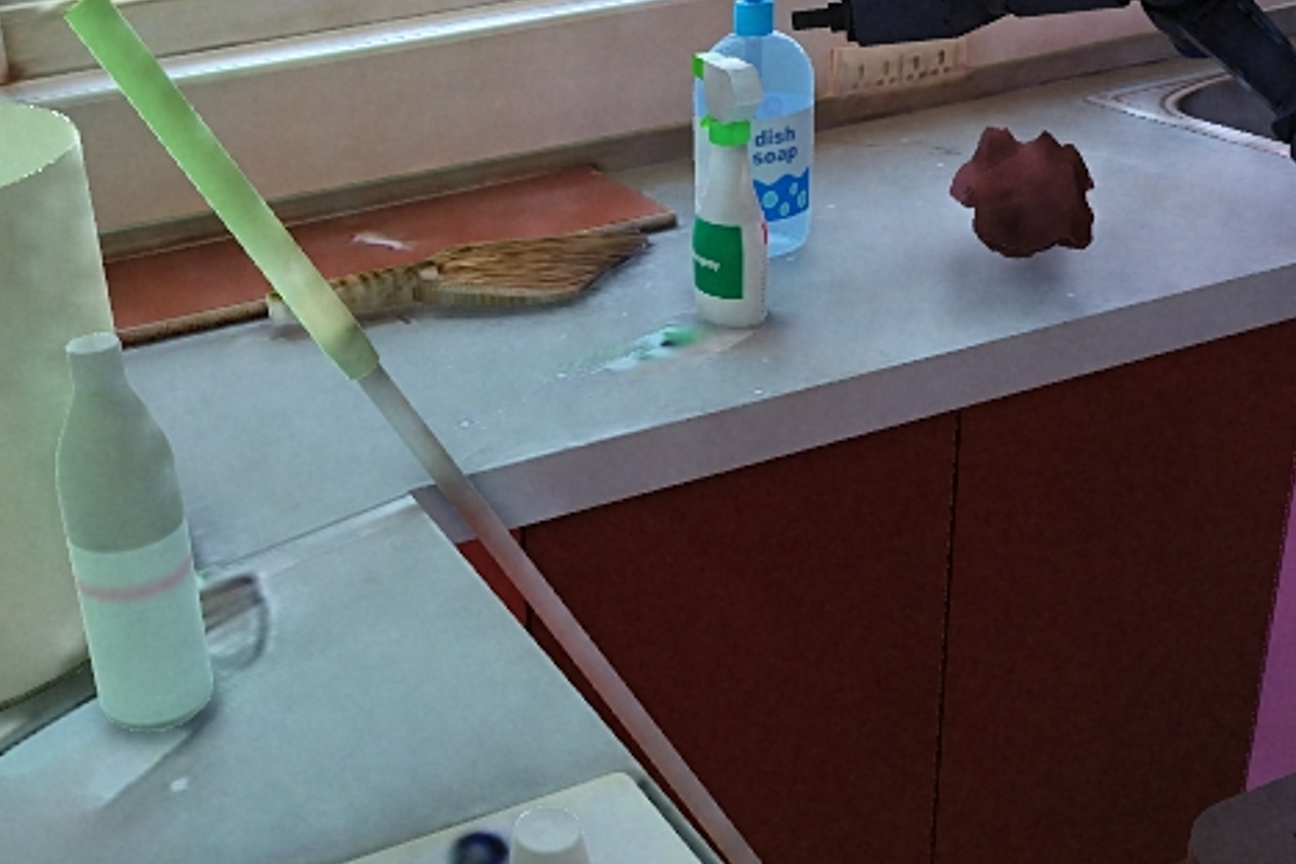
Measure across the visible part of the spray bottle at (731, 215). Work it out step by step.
Actual size ~ 22.5 cm
Edges: (731, 58), (731, 329)
Size in pixels = 329 - 58 = 271 px
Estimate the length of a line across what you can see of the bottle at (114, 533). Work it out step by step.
Actual size ~ 6.2 cm
Edges: (66, 542), (184, 522)
Size in pixels = sqrt((184 - 66)**2 + (542 - 522)**2) = 120 px
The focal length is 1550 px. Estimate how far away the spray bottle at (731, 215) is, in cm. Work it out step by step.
Depth = focal length * actual size / size in pixels = 1550 * 22.5 / 271 = 128.7 cm
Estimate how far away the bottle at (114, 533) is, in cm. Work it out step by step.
Depth = focal length * actual size / size in pixels = 1550 * 6.2 / 120 = 80.1 cm
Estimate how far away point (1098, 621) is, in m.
1.44
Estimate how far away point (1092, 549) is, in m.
1.41
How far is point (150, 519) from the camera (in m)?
0.81
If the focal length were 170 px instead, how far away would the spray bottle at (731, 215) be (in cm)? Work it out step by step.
Depth = focal length * actual size / size in pixels = 170 * 22.5 / 271 = 14.1 cm
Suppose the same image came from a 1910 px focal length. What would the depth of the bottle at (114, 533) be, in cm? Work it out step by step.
Depth = focal length * actual size / size in pixels = 1910 * 6.2 / 120 = 98.7 cm
